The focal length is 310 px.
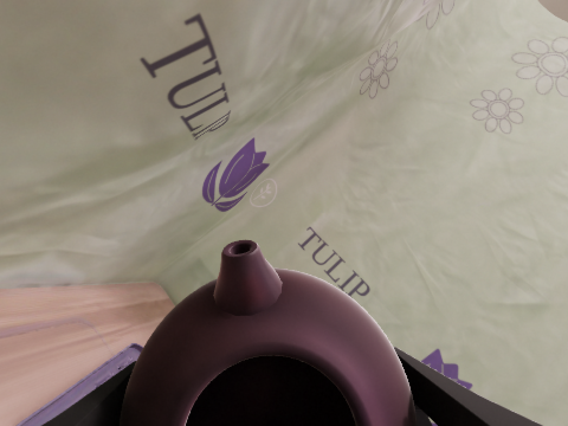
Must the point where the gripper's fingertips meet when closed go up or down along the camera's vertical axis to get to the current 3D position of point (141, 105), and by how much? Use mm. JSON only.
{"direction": "up", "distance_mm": 133}

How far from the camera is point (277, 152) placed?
1.906 feet

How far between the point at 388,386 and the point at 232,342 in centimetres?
3.9

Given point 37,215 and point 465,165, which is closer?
point 37,215

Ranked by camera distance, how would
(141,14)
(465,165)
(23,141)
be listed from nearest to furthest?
(141,14)
(23,141)
(465,165)

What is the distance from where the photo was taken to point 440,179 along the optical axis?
0.674 meters

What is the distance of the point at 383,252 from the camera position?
2.111 feet

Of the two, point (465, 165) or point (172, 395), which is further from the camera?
point (465, 165)

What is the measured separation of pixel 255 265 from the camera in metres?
0.072

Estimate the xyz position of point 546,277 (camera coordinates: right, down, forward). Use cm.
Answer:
(50.0, 12.4, 62.3)

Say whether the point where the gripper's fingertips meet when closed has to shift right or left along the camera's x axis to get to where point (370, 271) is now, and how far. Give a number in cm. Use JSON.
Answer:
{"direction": "right", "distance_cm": 18.0}

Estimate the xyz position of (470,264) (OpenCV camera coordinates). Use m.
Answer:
(0.366, 0.102, 0.634)

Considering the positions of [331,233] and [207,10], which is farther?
[331,233]

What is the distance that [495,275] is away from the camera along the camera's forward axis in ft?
2.059

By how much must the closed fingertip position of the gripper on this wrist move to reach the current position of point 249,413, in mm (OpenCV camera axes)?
(-6, 18, 5)

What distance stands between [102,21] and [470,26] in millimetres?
826

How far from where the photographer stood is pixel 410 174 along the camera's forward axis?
2.244 feet

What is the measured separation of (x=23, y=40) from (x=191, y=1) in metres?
0.087

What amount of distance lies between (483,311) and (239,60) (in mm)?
640

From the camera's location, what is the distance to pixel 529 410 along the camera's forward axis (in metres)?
0.577

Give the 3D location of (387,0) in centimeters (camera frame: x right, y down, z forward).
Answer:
(10.3, -21.4, 31.8)

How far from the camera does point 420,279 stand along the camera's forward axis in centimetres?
63.1

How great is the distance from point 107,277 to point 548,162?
856 mm

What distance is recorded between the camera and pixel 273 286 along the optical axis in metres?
0.078

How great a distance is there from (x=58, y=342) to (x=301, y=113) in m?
0.479

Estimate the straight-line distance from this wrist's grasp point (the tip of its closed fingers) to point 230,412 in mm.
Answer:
22

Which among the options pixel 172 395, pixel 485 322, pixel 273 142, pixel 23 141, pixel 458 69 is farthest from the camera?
pixel 458 69
